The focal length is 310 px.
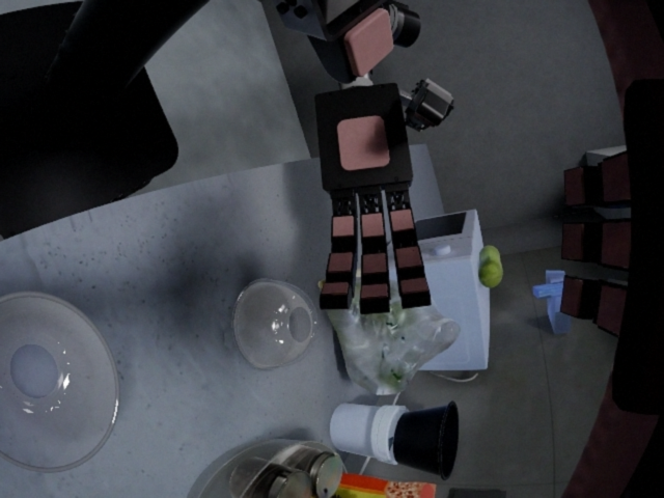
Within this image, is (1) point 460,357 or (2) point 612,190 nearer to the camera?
(2) point 612,190

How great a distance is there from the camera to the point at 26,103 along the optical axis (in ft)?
1.27

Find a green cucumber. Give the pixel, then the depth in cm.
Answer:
[487,271], 60.5 cm

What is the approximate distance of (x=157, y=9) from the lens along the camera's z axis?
0.878 feet

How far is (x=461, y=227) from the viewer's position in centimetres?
77.3

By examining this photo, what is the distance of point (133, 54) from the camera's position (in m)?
0.34

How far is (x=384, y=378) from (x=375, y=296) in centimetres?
25.7

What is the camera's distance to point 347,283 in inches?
11.40

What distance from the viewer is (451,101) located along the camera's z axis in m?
0.27

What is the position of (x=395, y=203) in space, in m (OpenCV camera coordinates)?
(0.076, -0.053, 0.362)

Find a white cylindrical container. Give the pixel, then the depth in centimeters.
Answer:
(350, 437), 48.8 centimeters

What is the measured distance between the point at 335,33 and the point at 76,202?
696mm

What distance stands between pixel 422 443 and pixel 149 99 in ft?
3.28

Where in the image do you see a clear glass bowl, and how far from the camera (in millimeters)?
[271,336], 360 millimeters

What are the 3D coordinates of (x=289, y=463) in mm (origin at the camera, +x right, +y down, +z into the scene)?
(-54, 275, 334)

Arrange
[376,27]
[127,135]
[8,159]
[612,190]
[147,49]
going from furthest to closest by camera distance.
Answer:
[127,135], [8,159], [147,49], [612,190], [376,27]

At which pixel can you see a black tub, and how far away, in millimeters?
(432, 452), 400 millimeters

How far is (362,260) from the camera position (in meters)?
0.33

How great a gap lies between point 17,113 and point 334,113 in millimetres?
677

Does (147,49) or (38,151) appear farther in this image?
(38,151)

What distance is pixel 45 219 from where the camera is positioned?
0.44 meters
